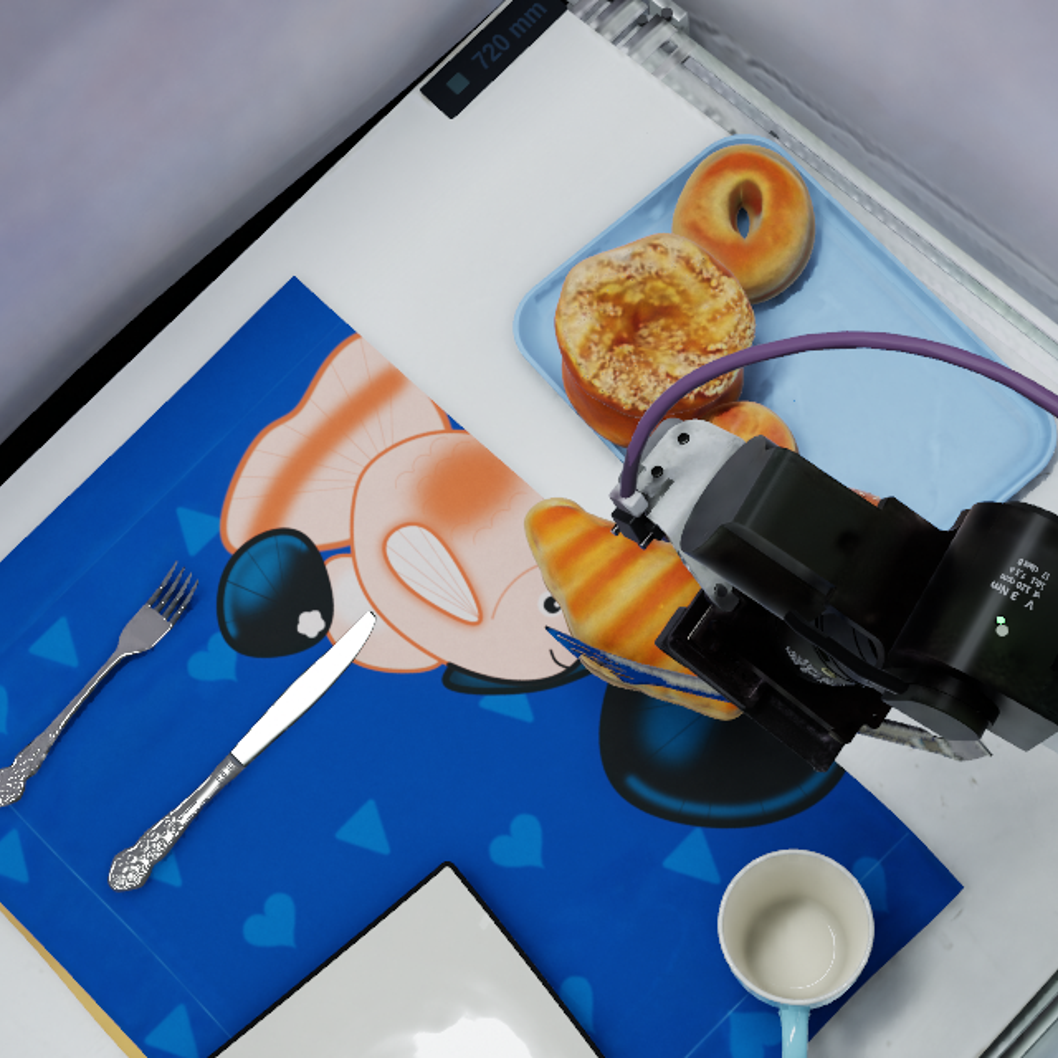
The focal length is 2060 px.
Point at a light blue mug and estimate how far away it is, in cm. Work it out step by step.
Location: (802, 939)
Edges: (755, 859), (837, 998)
Span in the image = sqrt((837 - 755)^2 + (998 - 859)^2) = 161 px
Real span: about 8.5 cm
Depth = focal length * real span / span in the image = 2060 * 8.5 / 161 = 108.8 cm
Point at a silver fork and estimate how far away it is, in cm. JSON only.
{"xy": [138, 637], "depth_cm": 133.1}
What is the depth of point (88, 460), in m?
1.38
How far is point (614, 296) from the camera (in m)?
1.27
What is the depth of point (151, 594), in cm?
134.3
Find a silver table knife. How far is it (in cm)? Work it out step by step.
Location: (131, 873)
Edges: (111, 889), (373, 626)
Span in the image = sqrt((373 - 111)^2 + (889 - 626)^2) = 371 px
Real span: about 23.1 cm
Depth = focal length * real span / span in the image = 2060 * 23.1 / 371 = 128.3 cm
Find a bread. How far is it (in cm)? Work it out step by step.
Location: (711, 207)
Edges: (697, 167), (806, 265)
Span in the image = sqrt((806 - 697)^2 + (265 - 167)^2) = 147 px
Real span: about 9.9 cm
Depth = focal length * real span / span in the image = 2060 * 9.9 / 147 = 138.7 cm
